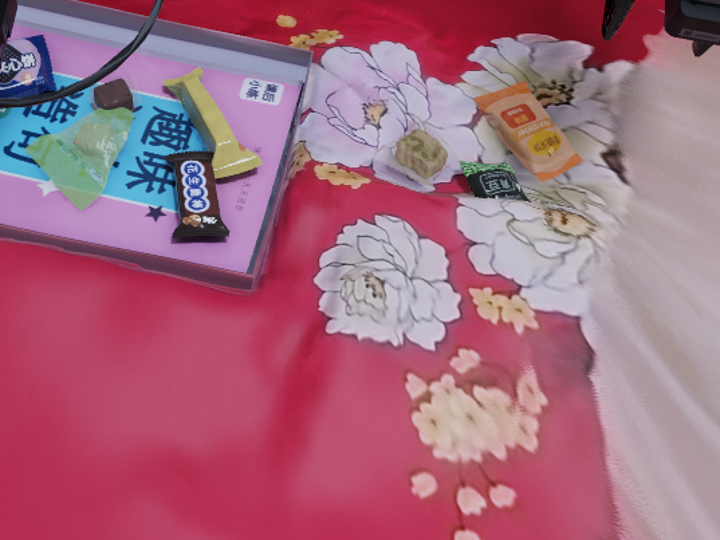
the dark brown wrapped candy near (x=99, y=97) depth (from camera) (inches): 29.9
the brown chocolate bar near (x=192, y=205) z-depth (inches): 28.2
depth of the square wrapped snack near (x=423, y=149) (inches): 30.1
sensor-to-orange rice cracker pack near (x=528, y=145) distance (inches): 31.1
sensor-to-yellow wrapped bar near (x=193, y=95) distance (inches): 30.0
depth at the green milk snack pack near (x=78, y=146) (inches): 29.0
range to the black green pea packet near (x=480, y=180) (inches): 30.2
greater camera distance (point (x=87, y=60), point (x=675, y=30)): point (x=87, y=60)
